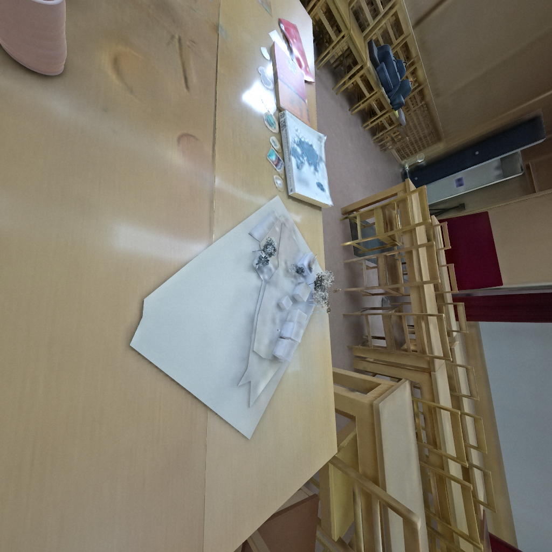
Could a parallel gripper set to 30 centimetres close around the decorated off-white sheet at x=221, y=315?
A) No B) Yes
A
